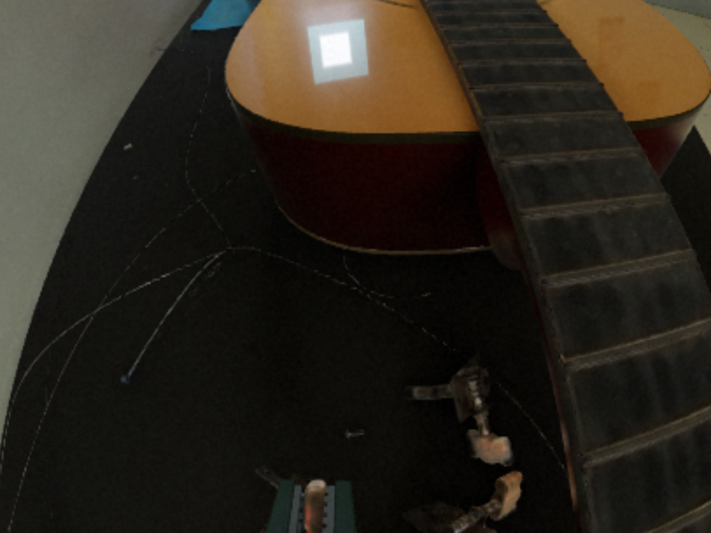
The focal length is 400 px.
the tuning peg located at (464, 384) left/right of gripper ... Right.
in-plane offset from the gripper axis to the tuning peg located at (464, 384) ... Right: 5.8cm and up: 1.6cm.
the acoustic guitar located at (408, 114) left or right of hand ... Right.
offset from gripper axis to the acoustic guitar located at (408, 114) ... Right: 3.2cm and up: 12.0cm.
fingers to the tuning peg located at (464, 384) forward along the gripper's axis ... 4.8cm.
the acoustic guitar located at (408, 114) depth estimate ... 13.8cm.
